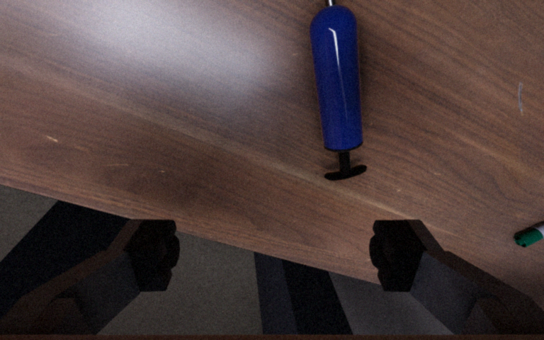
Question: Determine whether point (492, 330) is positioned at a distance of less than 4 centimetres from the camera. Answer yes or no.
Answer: no

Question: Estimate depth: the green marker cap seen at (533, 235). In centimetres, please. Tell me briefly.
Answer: I'd estimate 36.9 centimetres.

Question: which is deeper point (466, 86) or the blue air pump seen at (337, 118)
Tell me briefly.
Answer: Point (466, 86) is further.

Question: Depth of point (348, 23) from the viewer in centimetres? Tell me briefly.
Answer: 19.9 centimetres, roughly.

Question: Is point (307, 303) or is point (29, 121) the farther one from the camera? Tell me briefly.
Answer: Looks like point (307, 303).

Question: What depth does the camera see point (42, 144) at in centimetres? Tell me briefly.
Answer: Estimated at 24.2 centimetres.

